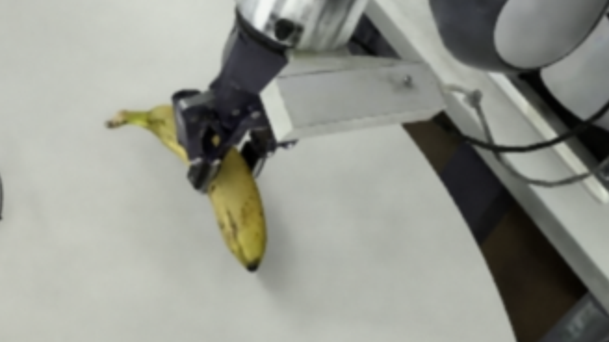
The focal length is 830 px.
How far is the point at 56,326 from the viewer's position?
1.921ft

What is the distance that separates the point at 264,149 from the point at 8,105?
0.238 m

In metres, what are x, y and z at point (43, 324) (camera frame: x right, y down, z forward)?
(-0.187, 0.110, 0.583)

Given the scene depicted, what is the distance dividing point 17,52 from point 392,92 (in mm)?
396

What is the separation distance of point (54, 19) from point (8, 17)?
4.5cm

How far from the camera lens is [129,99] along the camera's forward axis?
777 mm

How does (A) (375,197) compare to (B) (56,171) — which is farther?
(A) (375,197)

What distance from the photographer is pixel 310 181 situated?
2.587ft

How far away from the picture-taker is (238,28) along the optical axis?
1.879 feet

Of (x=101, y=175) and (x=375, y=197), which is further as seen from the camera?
(x=375, y=197)

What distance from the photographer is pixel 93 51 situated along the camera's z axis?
31.79 inches

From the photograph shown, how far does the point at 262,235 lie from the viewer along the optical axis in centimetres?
63.6

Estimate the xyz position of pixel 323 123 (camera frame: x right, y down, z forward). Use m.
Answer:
(0.012, -0.029, 0.513)

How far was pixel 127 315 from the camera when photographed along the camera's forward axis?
613 mm

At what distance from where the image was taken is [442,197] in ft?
2.760

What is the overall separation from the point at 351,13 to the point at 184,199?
0.253m
